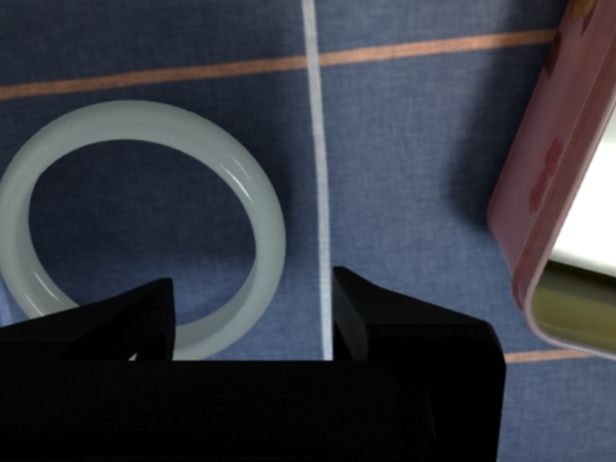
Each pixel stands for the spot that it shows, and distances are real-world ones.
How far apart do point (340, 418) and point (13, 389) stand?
1.80 inches

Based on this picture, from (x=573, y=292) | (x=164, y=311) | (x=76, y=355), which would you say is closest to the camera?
(x=76, y=355)

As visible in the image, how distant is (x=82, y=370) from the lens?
0.431 feet

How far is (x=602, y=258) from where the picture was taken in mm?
246

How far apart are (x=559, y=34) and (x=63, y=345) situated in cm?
14.5

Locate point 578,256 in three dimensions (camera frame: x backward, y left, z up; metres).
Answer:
(-0.245, -0.071, -0.007)

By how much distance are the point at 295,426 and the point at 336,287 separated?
2.67 inches

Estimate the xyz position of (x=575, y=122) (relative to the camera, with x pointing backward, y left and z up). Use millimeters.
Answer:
(-200, -58, 23)

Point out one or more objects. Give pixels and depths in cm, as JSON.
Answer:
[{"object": "pale jade bangle", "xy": [210, 148], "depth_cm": 22.4}]

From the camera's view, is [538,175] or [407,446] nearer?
[407,446]

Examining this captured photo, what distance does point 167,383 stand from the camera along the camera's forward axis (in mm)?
130

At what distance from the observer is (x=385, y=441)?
0.12m

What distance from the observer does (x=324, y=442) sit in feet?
0.39

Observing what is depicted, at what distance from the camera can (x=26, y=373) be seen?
131 mm

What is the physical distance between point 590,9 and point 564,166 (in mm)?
38

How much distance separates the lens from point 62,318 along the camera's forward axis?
0.514 feet

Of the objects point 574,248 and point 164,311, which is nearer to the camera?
point 164,311

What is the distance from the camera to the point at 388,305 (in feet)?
0.50
